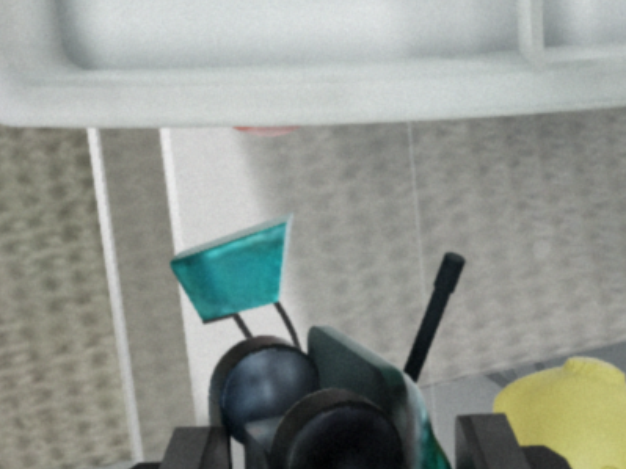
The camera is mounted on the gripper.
Query: Compared to pixel (399, 96), how much farther from the lens is the teal binder clip located at (245, 272), in metres? Just the number.
Result: 0.081
Query: What's the spatial distance between pixel (10, 39) and the teal binder clip located at (245, 272), in metres? Just the number.
Result: 0.092
Query: Need depth of pixel (10, 39) from the camera. [metres] Just the number.
Result: 0.182
Query: depth from camera for pixel (339, 90)
[metres] Just the number.
Result: 0.178
